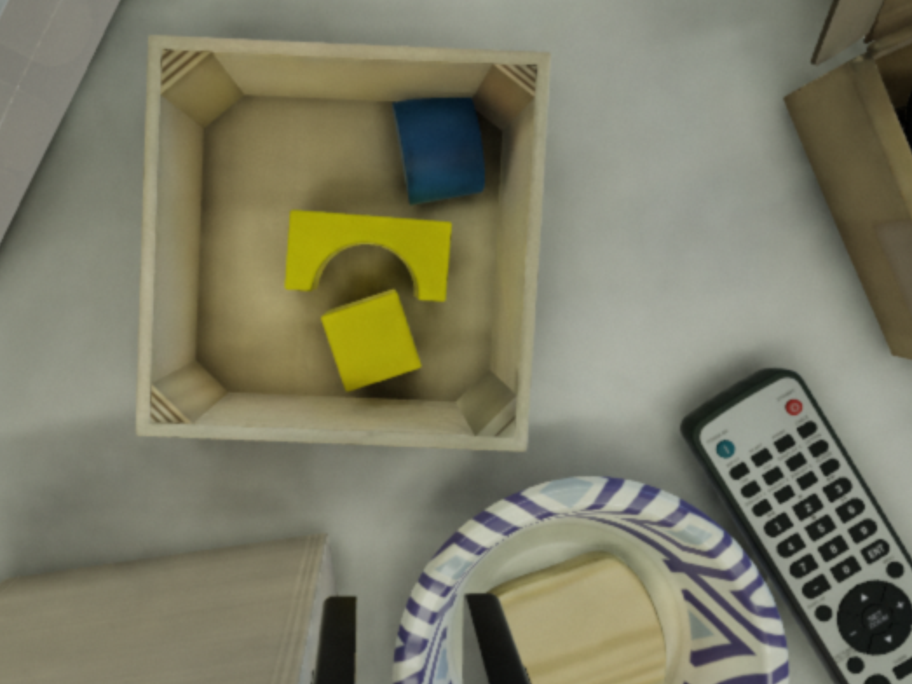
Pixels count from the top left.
(1) Which is closer to the manipulator's fingertips, the yellow block at (x=337, y=234) or the plastic bin at (x=49, y=49)?
Solution: The yellow block.
(2) What distance lies between the blue block at (x=429, y=128) and the tips of the gripper?
Solution: My estimate: 192 millimetres.
(3) Quick check: the yellow cube at (x=358, y=353) or the spot at pixel (x=560, y=314), which is closer to the claw?
Solution: The yellow cube at (x=358, y=353) is the nearer one.
